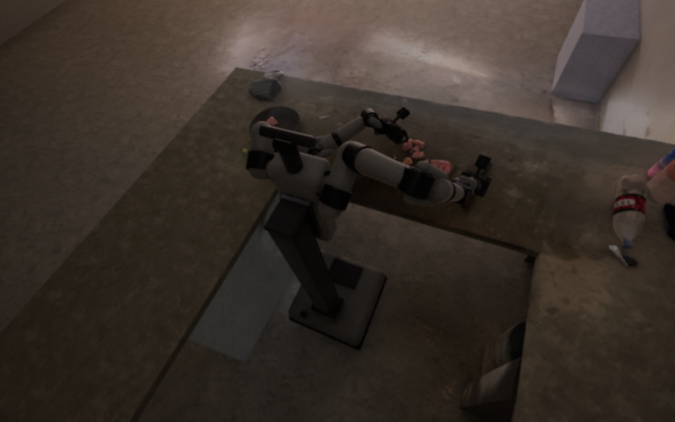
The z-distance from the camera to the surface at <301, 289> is 205.4 cm.
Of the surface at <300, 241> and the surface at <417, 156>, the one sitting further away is the surface at <417, 156>.
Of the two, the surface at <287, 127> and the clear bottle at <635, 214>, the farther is the surface at <287, 127>.
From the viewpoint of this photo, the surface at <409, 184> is 84.2 cm away.
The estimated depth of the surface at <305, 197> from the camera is 112.2 cm.
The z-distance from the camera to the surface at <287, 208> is 113.0 cm.
